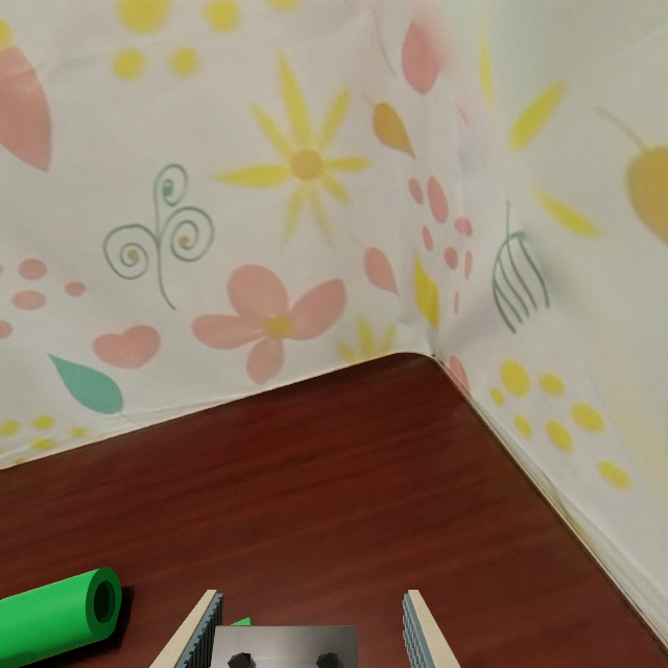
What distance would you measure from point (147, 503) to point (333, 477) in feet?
0.564

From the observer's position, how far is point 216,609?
6.22 inches

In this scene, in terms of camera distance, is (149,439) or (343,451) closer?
(343,451)

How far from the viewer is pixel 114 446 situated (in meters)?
0.433

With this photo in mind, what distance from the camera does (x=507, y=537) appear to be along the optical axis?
0.881 ft

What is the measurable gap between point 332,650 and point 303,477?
282 mm

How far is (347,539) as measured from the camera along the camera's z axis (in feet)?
0.952

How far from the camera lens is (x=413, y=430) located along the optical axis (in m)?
0.366

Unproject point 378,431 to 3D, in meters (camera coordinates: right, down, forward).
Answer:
(0.042, 0.093, 0.373)

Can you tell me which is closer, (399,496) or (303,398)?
(399,496)

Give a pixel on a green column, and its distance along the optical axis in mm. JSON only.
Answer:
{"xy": [54, 621], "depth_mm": 244}

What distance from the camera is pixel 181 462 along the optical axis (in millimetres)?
391

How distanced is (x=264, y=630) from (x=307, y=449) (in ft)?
0.994

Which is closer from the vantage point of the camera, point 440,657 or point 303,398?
point 440,657

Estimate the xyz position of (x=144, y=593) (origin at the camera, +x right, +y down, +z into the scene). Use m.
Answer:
(-0.138, 0.189, 0.286)

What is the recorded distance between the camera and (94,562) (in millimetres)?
316

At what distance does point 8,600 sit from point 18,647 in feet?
0.106

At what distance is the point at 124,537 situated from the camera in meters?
0.330
